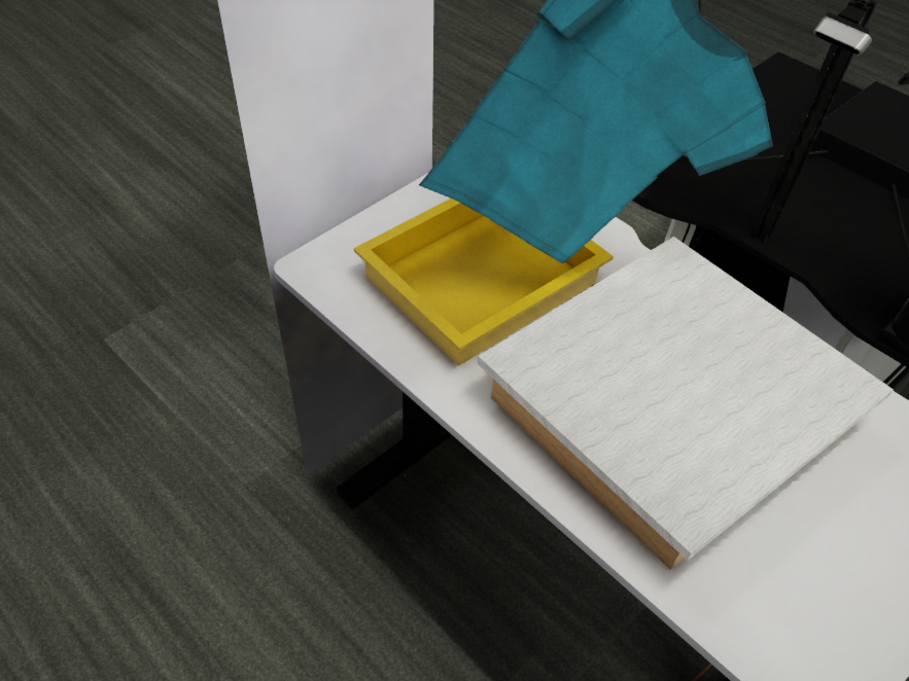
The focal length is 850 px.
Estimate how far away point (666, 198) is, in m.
1.695
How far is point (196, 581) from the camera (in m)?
2.035
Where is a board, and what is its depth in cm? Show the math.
Position in the image: (717, 403)
Edge pixels: (584, 291), (784, 482)
Apparent size = √((784 − 584)² + (482 − 291)²) = 277 px
True size ≈ 43.1 cm
Depth = focal length × true size / apparent size = 850 × 43.1 / 277 = 132.3 cm
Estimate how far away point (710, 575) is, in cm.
121.1
